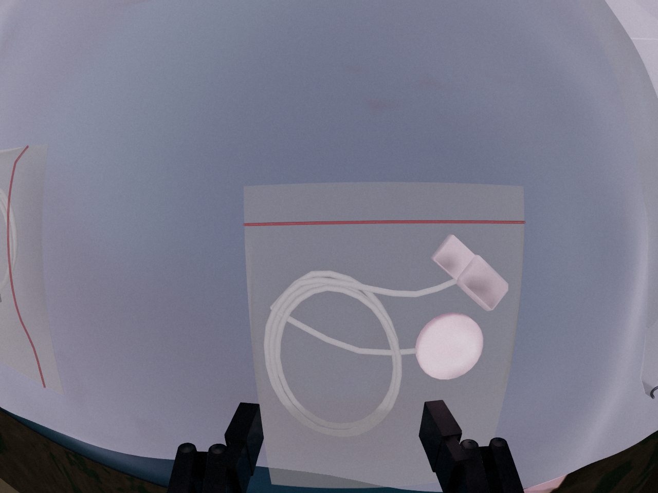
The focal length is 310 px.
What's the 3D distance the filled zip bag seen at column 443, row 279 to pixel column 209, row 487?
Around 10.2 centimetres
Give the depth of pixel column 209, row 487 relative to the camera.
Around 6.2 centimetres
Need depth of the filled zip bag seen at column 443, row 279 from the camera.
Around 10.9 centimetres
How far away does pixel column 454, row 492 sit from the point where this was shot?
Around 7.0 centimetres
